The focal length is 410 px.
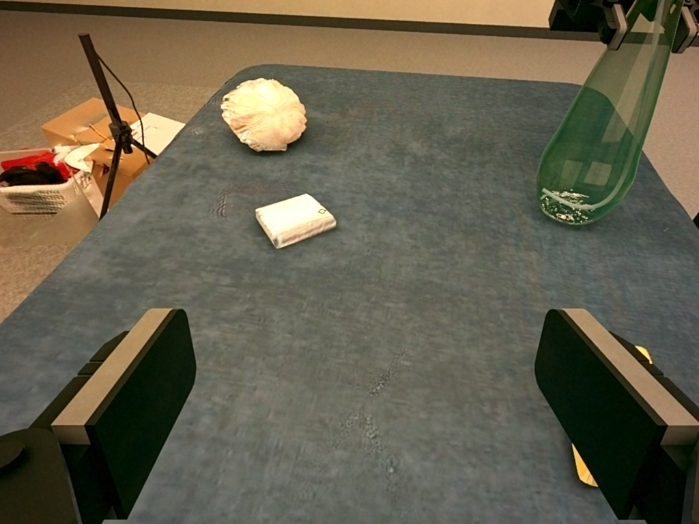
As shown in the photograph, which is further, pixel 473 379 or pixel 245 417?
pixel 473 379

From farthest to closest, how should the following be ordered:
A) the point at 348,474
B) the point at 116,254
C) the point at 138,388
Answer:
1. the point at 116,254
2. the point at 348,474
3. the point at 138,388

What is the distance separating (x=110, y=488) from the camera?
0.224ft

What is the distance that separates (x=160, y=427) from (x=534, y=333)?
36.0cm

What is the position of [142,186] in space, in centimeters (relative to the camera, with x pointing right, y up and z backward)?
(-27.2, 9.9, -54.3)

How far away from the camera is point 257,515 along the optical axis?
0.895 feet

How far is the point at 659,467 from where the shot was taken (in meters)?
0.064

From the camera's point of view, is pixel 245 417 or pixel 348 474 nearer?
pixel 348 474

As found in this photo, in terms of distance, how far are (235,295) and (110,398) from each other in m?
0.349

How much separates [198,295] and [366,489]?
238mm

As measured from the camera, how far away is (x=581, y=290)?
41.5 cm

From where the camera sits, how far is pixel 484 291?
0.413m

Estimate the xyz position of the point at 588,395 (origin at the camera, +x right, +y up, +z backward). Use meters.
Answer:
(0.047, -0.026, -0.080)

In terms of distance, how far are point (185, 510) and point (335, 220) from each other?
320 millimetres

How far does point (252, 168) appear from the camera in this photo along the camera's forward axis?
574mm

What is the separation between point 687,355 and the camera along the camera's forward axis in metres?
0.361

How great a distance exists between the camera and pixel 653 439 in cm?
6.4

